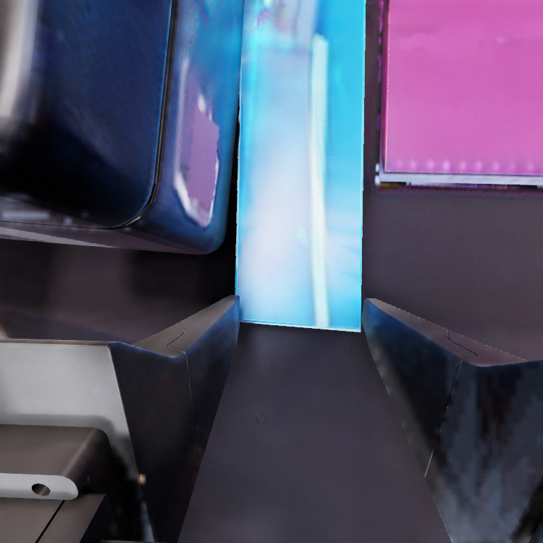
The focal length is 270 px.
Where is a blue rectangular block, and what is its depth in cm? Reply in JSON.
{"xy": [276, 245], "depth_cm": 11.0}
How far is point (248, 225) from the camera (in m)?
0.111
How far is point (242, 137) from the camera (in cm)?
11.6
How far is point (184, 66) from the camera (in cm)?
6.7
